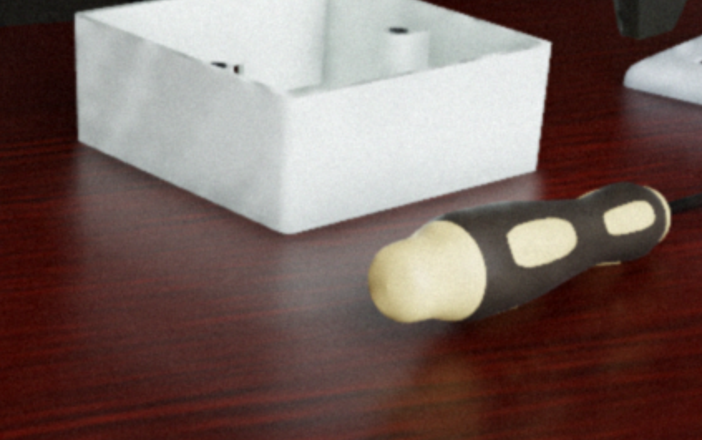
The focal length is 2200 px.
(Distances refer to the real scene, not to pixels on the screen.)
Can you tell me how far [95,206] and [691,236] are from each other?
144mm

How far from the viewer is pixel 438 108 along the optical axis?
53.8cm

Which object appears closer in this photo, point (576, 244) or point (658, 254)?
point (576, 244)

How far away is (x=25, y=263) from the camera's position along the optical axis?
1.618 ft

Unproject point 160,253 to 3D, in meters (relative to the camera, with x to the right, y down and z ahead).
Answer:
(-0.044, 0.008, 0.503)

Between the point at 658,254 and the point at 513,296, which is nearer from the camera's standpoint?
the point at 513,296

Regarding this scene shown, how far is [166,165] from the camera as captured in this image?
1.794ft

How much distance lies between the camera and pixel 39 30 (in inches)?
26.55

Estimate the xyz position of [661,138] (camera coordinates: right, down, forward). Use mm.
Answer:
(85, -22, 603)

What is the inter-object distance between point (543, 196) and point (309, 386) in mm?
133

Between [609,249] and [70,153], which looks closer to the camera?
[609,249]

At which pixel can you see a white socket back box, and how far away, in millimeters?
[452, 93], 540 millimeters

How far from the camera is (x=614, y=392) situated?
1.456 ft

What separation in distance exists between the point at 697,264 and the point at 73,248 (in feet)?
0.47

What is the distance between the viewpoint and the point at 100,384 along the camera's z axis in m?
0.43

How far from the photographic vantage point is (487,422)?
42.7 cm

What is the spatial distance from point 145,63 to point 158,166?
2.6cm

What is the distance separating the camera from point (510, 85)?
0.55 metres
